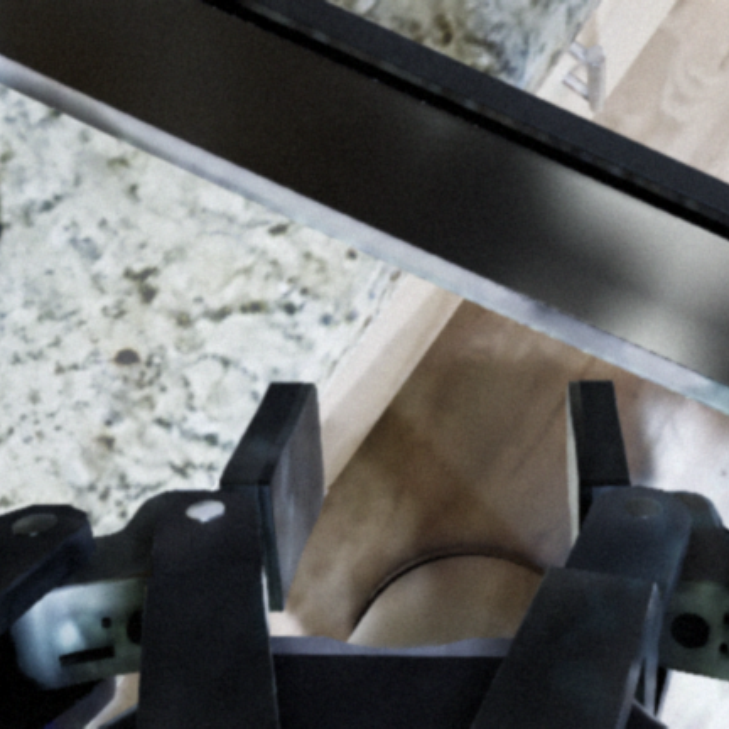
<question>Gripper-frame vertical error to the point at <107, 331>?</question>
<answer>10.4 cm down</answer>
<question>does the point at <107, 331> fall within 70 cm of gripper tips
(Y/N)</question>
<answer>Y</answer>
